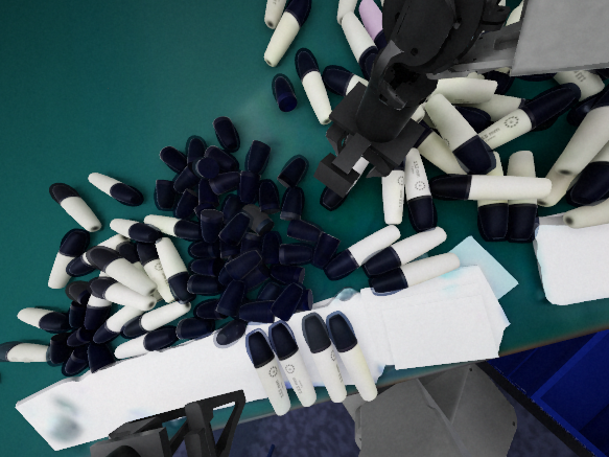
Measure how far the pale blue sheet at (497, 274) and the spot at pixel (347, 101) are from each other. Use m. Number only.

0.346

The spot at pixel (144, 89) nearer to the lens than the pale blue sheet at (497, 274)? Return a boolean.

false

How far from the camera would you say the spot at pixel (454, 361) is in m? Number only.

0.315

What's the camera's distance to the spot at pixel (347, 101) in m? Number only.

0.265

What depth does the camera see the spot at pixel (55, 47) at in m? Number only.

0.611

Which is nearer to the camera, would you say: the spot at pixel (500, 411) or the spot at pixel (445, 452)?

spot at pixel (445, 452)

